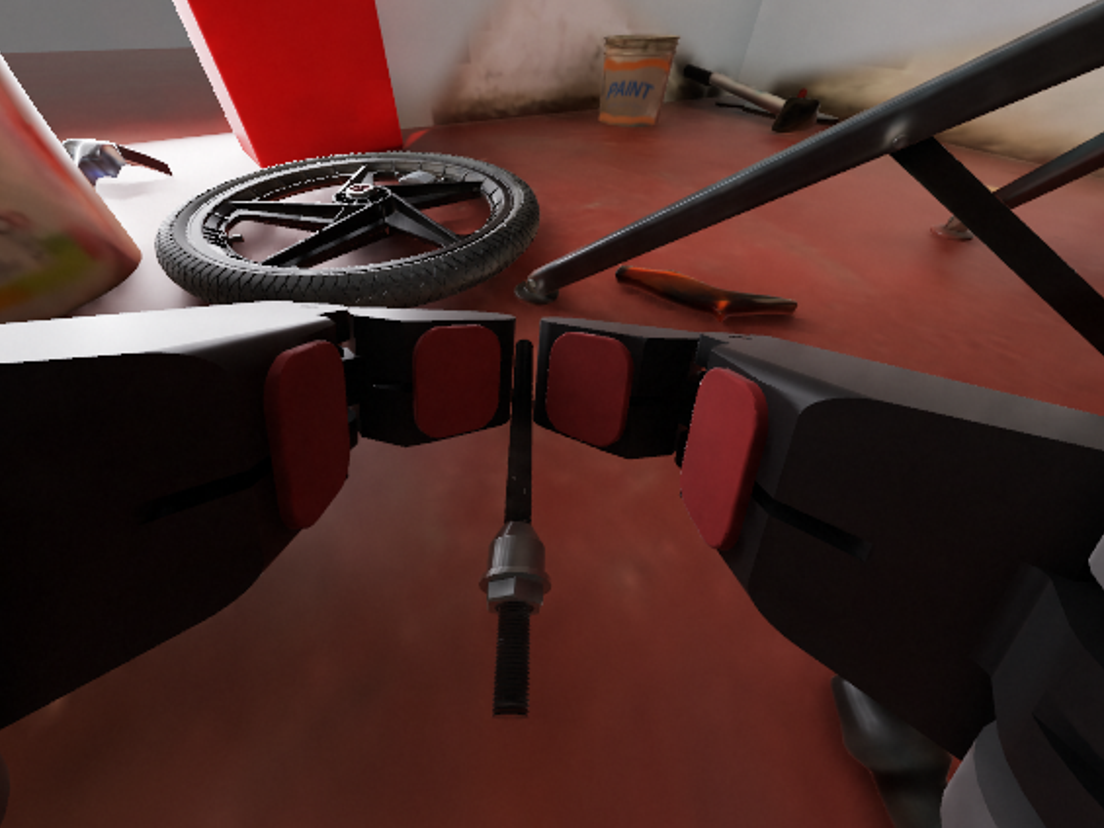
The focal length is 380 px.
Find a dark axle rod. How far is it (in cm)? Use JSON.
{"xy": [522, 584], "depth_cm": 9.7}
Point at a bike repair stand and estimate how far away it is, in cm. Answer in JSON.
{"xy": [977, 84], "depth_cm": 21.0}
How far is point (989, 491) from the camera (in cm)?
4.2
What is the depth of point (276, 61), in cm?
69.0
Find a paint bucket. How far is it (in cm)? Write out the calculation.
Location: (634, 90)
Edges: (601, 77), (668, 82)
Size in the image = √((668 − 601)² + (82 − 77)²) = 67 px
Physical size ≈ 18.2 cm
Distance from the camera = focal length × physical size ÷ size in the image = 380 × 18.2 ÷ 67 = 103.2 cm
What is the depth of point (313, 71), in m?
0.727
